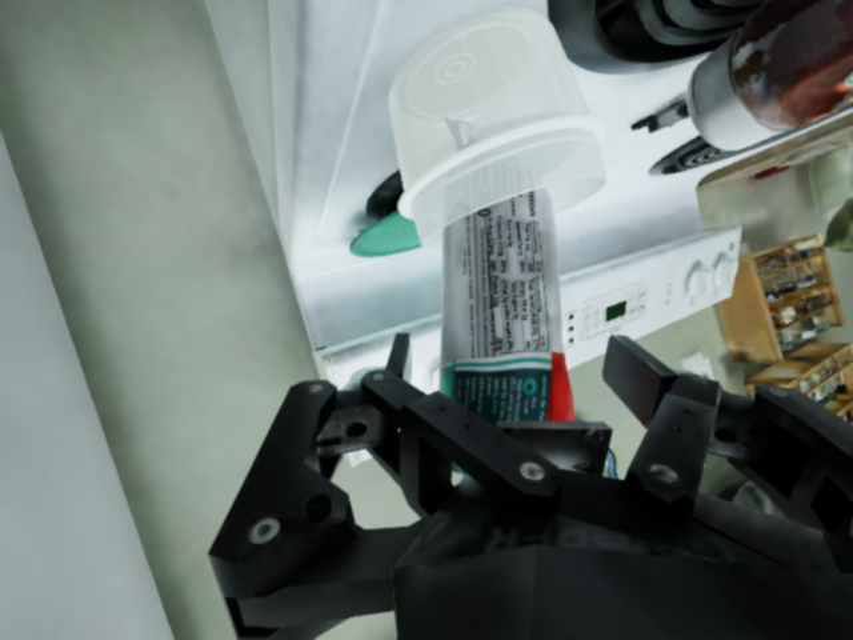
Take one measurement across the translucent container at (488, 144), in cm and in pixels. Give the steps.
Real span ≈ 7.3 cm
Edges: (396, 149), (582, 93)
Span in the image = sqrt((582 - 396)^2 + (149 - 93)^2) = 194 px
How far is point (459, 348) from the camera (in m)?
0.135
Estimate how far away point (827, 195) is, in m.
0.938
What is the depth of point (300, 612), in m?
0.064
